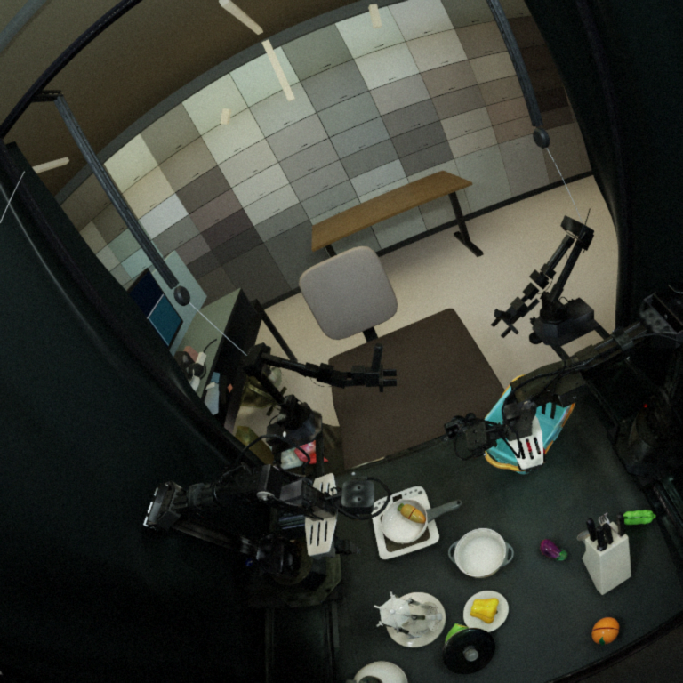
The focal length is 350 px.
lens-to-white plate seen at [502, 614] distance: 53.4 cm
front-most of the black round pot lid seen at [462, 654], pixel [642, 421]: the black round pot lid seen at [462, 654]
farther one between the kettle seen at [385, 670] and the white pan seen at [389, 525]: the white pan
